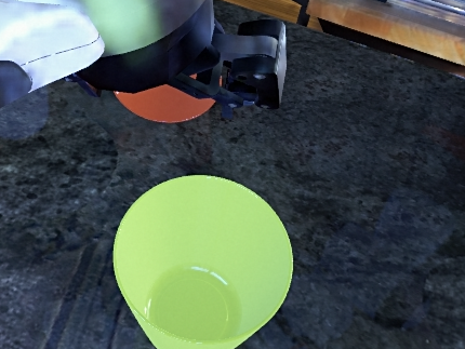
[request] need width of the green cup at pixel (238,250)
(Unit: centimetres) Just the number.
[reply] 7.7
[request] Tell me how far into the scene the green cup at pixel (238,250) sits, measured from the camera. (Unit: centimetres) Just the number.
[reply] 25.4
